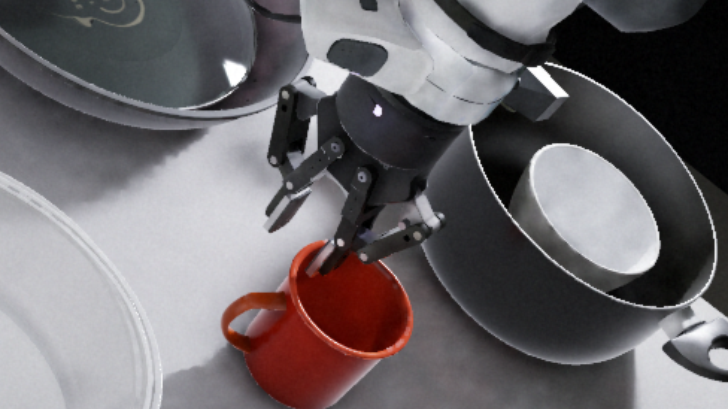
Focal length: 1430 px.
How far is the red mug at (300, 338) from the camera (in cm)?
94.5
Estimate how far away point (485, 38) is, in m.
0.764
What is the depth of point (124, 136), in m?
1.005
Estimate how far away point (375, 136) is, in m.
0.831
